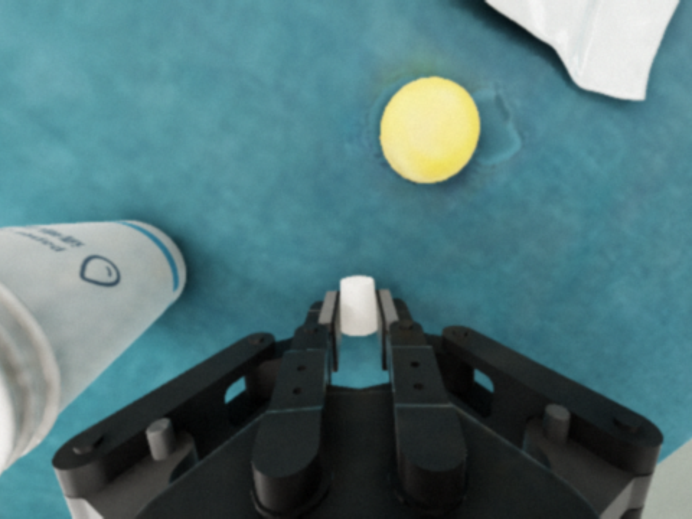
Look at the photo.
Operator: To pick up the yellow round toy, how wide is it across (inches)?
Robot: about 1.7 in
